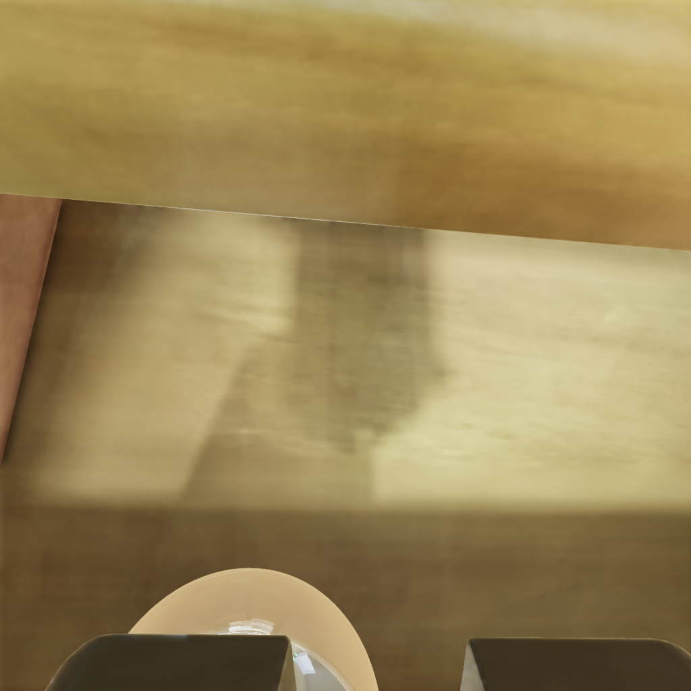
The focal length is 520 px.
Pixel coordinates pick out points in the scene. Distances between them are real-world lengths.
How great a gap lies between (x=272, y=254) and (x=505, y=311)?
140 mm

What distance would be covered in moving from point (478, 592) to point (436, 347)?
0.412 ft

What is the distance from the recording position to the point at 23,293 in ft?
0.842

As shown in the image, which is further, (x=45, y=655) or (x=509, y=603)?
(x=509, y=603)

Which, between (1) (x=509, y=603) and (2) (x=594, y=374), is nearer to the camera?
(1) (x=509, y=603)

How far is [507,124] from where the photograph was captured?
42mm

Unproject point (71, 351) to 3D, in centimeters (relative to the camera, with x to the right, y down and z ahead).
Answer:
(-14.0, 0.3, 26.6)

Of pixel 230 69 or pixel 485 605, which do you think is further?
pixel 485 605

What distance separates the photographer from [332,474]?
10.33 inches

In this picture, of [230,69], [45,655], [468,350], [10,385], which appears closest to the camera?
[230,69]

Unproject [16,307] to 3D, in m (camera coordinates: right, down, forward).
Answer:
(-0.158, -0.018, 0.251)

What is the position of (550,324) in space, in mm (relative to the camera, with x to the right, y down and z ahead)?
(121, -13, 308)

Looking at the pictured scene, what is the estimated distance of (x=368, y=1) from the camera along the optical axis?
0.110 ft

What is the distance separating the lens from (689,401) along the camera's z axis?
30.2cm

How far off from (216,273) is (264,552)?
0.487ft

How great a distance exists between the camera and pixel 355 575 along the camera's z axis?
24.8 centimetres

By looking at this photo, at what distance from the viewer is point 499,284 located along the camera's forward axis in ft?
1.025

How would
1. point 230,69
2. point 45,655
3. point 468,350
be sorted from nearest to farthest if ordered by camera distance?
point 230,69 → point 45,655 → point 468,350

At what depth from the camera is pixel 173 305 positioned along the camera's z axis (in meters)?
0.282

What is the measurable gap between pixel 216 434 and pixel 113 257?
115 mm

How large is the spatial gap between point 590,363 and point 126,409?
0.836 ft

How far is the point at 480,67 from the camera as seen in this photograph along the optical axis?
3.7 cm

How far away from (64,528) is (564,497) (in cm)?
24.5
